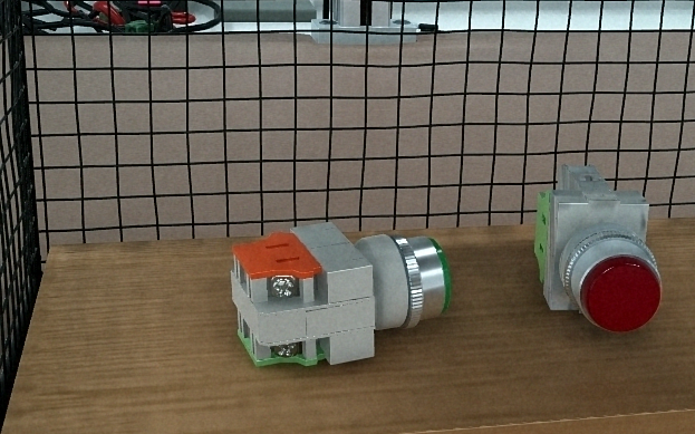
<question>From the viewpoint of this shot, is the push button switch at <604, 272> under 50 centimeters away?</question>
<answer>yes</answer>
<question>need distance the surface at <515, 116> to the push button switch at <604, 272></question>
<answer>approx. 36.0 centimeters</answer>
<question>Nearer to camera: the surface at <328, 325>, or the surface at <515, 116>?</question>
<answer>the surface at <328, 325></answer>
<question>Could you estimate how far the surface at <40, 50> is from the camera?</question>
<answer>approx. 83.0 centimeters</answer>
<question>Compared to the surface at <543, 203>, how much farther from the lens is the surface at <606, 39>?</question>
<answer>approx. 54.1 centimeters</answer>
<question>Please report the distance between the lens and the surface at <19, 48>.</question>
<answer>approx. 38.9 centimeters</answer>
